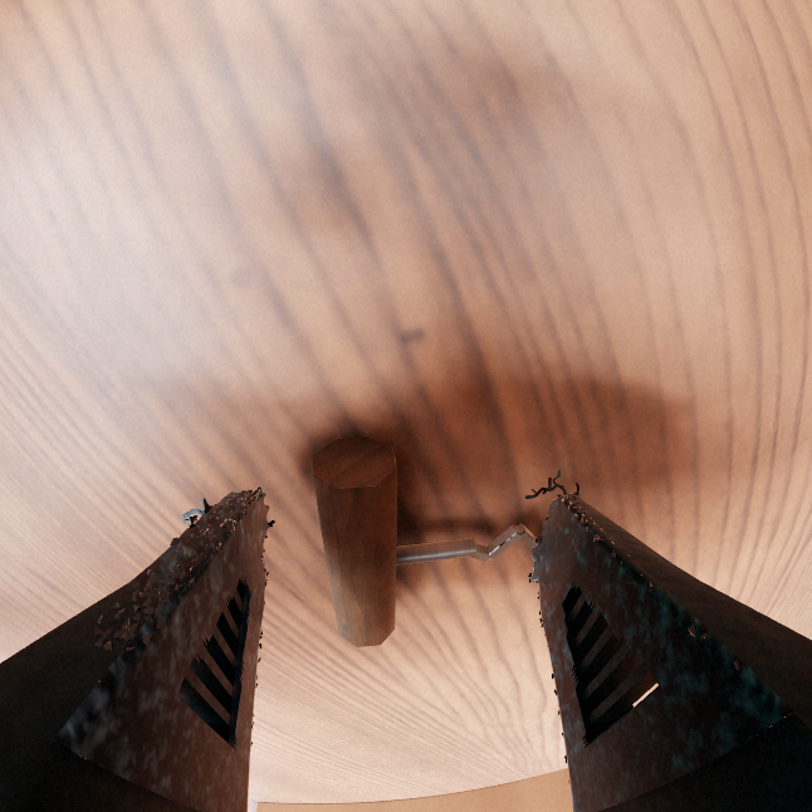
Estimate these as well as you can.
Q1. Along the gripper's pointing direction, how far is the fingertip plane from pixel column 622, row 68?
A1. 1.6 cm

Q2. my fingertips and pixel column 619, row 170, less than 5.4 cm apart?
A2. No

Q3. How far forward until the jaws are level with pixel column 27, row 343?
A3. 1.3 cm

